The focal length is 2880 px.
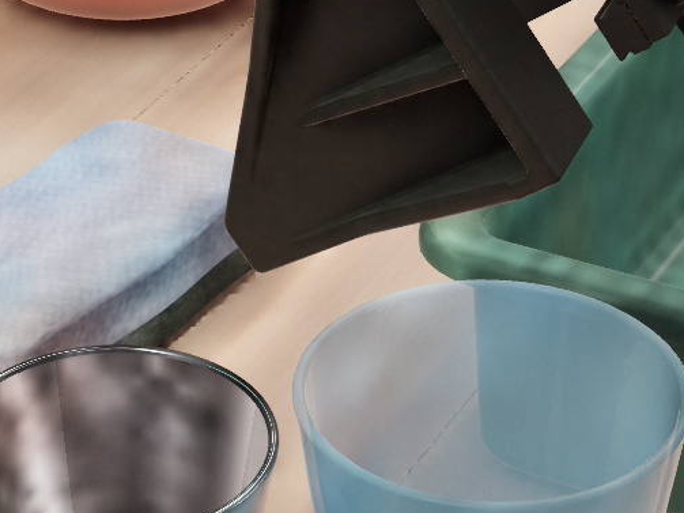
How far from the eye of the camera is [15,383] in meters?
0.61

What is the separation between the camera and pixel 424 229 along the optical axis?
672 millimetres

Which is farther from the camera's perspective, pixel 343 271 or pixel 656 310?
pixel 343 271

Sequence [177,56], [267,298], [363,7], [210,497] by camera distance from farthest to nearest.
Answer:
[177,56] > [267,298] > [210,497] > [363,7]

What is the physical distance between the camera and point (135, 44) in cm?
90.0

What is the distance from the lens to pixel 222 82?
0.88 meters

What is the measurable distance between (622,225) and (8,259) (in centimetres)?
16.2

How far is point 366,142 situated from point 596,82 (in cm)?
23.7

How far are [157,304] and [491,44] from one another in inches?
11.44

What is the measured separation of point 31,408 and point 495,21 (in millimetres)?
182

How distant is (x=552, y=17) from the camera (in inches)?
36.09

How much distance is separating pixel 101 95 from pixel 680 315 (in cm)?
28.2

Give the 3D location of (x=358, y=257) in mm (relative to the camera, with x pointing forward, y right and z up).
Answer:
(794, 5, 0)

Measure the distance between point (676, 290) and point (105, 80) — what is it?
282 mm

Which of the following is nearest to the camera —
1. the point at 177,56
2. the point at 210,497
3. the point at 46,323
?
the point at 210,497

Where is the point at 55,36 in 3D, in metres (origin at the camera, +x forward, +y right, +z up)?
(0.904, -0.090, 0.069)

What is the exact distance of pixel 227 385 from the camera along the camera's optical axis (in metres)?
0.61

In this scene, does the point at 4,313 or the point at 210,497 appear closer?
the point at 210,497

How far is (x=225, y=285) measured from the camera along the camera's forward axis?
777 millimetres

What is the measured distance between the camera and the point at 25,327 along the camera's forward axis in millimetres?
716

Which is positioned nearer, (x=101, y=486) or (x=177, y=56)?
(x=101, y=486)

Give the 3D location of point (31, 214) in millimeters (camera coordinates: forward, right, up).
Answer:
(761, -82, 11)

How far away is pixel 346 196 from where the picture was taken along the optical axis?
512 millimetres
